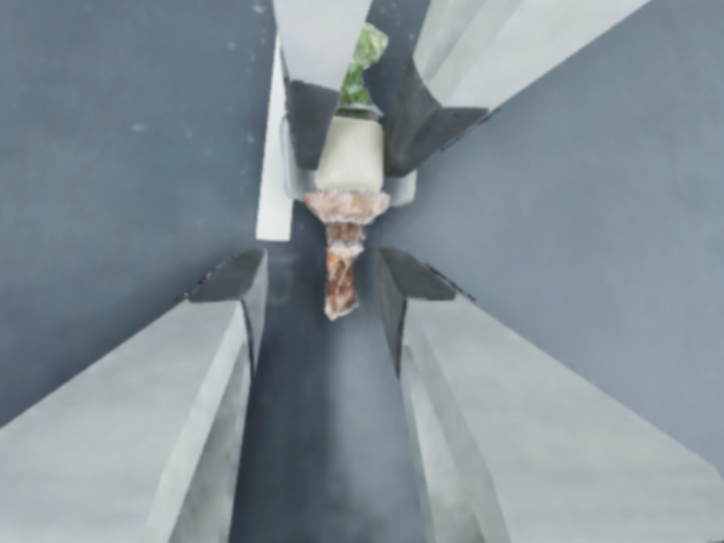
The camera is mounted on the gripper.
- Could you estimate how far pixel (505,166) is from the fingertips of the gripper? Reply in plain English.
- Estimated at 0.076 meters.
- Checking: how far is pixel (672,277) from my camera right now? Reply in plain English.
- Pixel (672,277) sits about 0.182 meters away.
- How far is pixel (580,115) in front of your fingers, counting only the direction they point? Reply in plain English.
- Close to 0.074 meters.
